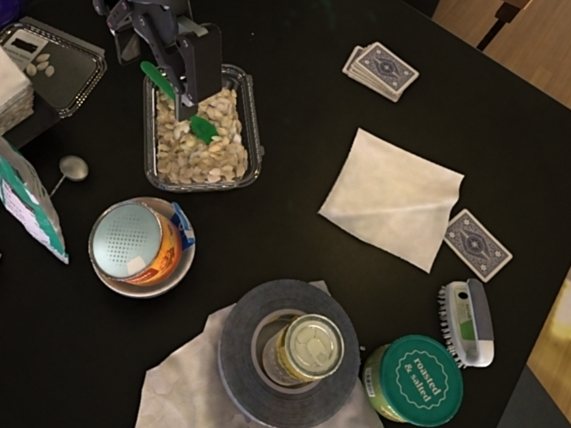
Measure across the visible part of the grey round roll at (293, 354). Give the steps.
True size ≈ 15.8 cm
Endpoints: (217, 354), (359, 354)
Size in pixels = 359 - 217 = 142 px
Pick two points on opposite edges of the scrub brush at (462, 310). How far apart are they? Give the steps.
True size ≈ 10.0 cm
Endpoints: (457, 281), (474, 366)
Size in pixels = √((474 - 457)² + (366 - 281)²) = 87 px
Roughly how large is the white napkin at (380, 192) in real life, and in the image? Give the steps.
True size ≈ 16.4 cm
Endpoints: (340, 172), (447, 225)
Size in pixels = √((447 - 340)² + (225 - 172)²) = 119 px
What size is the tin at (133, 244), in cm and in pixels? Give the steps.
True size ≈ 10.2 cm
Endpoints: (94, 225), (177, 266)
Size in pixels = √((177 - 94)² + (266 - 225)²) = 93 px
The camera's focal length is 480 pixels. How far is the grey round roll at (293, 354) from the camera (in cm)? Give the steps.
Distance from the camera = focal length · true size / size in pixels = 480 · 15.8 / 142 = 53.4 cm
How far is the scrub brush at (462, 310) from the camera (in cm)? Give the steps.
Distance from the camera = focal length · true size / size in pixels = 480 · 10.0 / 87 = 55.2 cm
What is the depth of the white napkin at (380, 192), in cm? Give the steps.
Distance from the camera = focal length · true size / size in pixels = 480 · 16.4 / 119 = 66.2 cm
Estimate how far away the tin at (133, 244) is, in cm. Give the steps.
Distance from the camera = focal length · true size / size in pixels = 480 · 10.2 / 93 = 52.6 cm
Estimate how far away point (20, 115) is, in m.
0.614
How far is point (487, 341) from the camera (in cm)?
54.0
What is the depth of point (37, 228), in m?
0.505
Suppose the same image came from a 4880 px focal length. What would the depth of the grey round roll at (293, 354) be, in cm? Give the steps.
Distance from the camera = focal length · true size / size in pixels = 4880 · 15.8 / 142 = 543.0 cm
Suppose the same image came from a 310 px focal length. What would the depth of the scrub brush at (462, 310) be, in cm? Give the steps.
Distance from the camera = focal length · true size / size in pixels = 310 · 10.0 / 87 = 35.6 cm
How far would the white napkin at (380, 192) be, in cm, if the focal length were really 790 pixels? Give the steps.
Distance from the camera = focal length · true size / size in pixels = 790 · 16.4 / 119 = 108.9 cm
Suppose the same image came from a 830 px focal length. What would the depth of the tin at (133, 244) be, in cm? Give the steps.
Distance from the camera = focal length · true size / size in pixels = 830 · 10.2 / 93 = 91.0 cm
